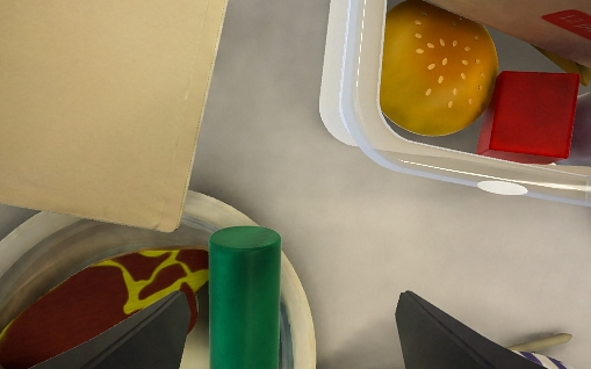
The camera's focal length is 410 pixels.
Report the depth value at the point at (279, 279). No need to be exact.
7 inches.
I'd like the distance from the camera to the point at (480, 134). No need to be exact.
9 inches.
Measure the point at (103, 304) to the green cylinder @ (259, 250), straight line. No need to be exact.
3 inches.
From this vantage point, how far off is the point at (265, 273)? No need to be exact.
6 inches.
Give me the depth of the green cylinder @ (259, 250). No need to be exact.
6 inches.
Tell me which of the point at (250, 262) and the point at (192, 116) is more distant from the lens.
The point at (250, 262).
